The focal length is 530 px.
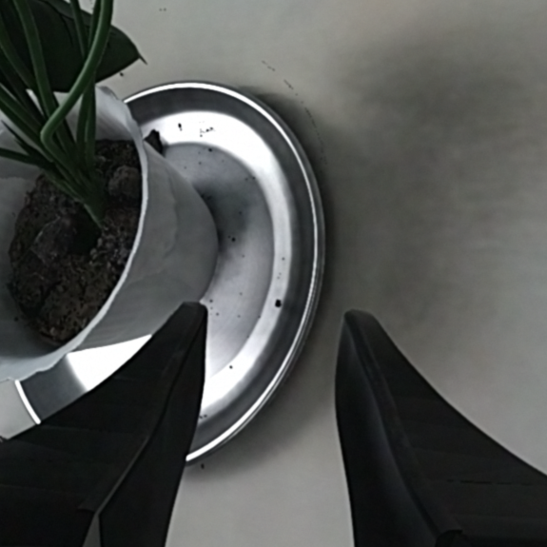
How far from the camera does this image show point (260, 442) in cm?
24.9

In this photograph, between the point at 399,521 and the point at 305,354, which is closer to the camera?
the point at 399,521

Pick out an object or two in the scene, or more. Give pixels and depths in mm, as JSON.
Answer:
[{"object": "green plant", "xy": [9, 22], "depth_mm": 173}]

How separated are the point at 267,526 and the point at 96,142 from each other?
0.623 feet

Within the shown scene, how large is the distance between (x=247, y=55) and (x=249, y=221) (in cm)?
10.0

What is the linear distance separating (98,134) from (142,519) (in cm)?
21.1

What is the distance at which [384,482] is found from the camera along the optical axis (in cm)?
8.0

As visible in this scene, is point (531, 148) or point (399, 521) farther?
point (531, 148)

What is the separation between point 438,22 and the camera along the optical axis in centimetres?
23.8

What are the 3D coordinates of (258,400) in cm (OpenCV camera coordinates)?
(-0.6, 5.2, 23.1)

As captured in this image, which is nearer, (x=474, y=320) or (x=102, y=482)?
(x=102, y=482)

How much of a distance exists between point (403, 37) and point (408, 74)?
0.070 feet

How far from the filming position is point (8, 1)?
0.569ft

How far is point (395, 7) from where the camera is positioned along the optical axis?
0.249 meters

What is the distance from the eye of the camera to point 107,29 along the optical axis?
134 mm

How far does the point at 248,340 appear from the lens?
256 mm

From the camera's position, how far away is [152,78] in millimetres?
321

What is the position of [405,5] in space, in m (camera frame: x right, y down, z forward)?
(0.067, -0.135, 0.247)
